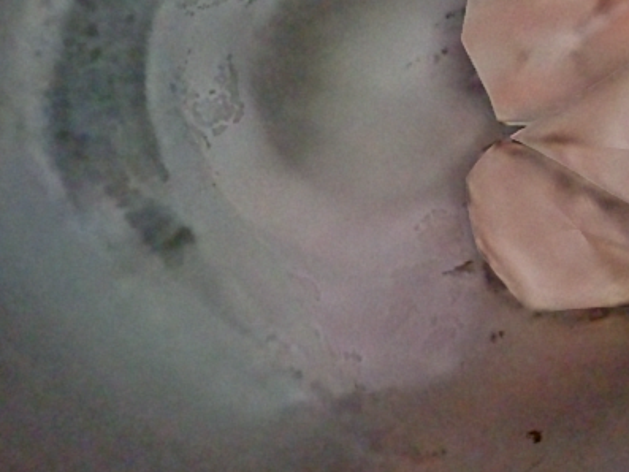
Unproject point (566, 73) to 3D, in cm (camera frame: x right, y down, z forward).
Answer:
(7.3, -4.7, 29.9)

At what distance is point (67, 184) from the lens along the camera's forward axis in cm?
33.1

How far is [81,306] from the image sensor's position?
319 mm

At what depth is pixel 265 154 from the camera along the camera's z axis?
1.125 ft

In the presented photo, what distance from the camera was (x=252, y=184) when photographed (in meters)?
0.34

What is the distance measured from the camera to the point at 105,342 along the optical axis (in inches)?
12.42

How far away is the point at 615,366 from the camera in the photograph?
302 millimetres

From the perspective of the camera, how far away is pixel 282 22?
0.35 meters

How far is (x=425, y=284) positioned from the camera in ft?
1.09
